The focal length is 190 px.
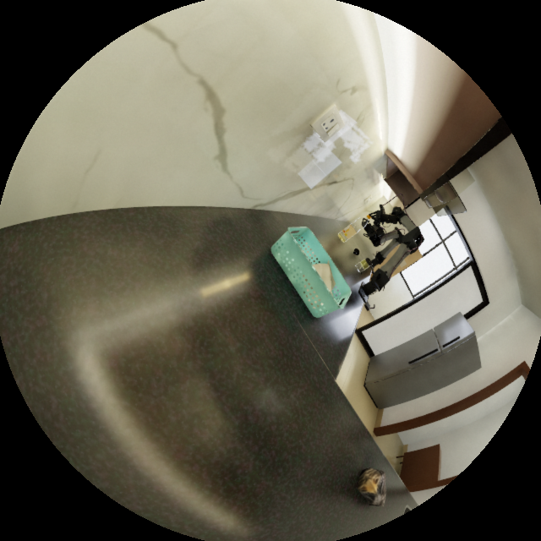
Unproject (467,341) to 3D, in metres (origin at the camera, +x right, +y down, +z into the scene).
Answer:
(2.193, 0.784, 1.205)

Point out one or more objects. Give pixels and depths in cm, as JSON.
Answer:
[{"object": "clear plastic bottle", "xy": [346, 236], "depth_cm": 126.9}, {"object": "teal plastic basket", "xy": [292, 249], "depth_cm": 50.0}]

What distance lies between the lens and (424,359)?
1537mm

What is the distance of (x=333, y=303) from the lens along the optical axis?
1.531 ft

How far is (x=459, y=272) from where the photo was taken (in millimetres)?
1683

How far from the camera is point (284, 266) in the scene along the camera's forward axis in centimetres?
52.6

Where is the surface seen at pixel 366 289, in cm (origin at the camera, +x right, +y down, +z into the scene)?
(49.5, 9.8, 90.1)

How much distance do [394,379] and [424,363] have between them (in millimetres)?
436

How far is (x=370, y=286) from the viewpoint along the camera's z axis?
88.7 cm

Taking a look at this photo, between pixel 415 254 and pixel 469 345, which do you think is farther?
pixel 415 254

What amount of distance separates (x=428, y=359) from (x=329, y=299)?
7.173 ft

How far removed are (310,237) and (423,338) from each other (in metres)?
2.505

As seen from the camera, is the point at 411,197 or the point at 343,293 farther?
the point at 411,197

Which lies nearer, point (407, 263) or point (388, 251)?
point (388, 251)

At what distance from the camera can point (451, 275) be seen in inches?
69.61

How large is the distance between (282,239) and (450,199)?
0.971 metres

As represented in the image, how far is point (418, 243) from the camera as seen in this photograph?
806 millimetres

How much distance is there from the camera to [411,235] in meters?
0.801
